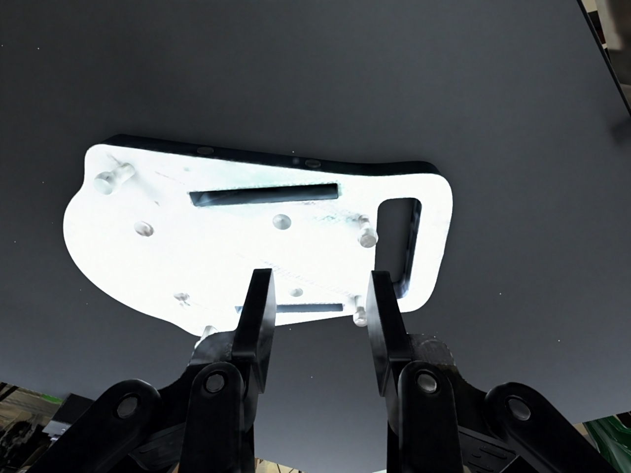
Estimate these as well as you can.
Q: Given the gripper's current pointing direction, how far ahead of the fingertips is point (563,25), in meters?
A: 0.091
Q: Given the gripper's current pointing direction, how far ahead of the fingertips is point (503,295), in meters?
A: 0.097
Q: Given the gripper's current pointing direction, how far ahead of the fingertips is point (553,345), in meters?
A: 0.098
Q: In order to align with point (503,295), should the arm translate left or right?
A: right
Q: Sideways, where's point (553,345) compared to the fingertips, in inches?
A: right by 9.9
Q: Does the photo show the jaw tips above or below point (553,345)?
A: above
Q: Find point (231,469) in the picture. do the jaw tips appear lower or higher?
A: higher
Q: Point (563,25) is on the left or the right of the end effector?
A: right
